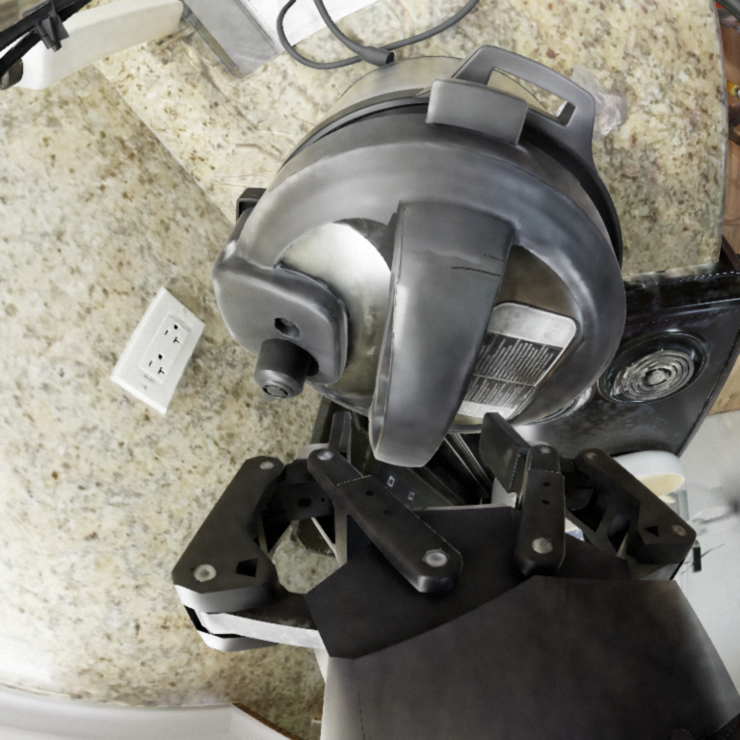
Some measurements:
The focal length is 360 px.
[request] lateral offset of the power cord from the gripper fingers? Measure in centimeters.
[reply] left 0.9
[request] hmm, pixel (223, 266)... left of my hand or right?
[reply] left
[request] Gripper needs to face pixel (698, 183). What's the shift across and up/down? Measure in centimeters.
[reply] right 34.4 and up 19.9
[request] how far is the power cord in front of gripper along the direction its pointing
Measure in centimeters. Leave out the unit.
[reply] 12.6
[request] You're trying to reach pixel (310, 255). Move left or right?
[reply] left
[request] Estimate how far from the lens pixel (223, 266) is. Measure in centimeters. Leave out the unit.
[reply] 17.1
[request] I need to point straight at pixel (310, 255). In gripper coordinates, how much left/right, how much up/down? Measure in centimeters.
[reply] left 4.8 and up 7.8
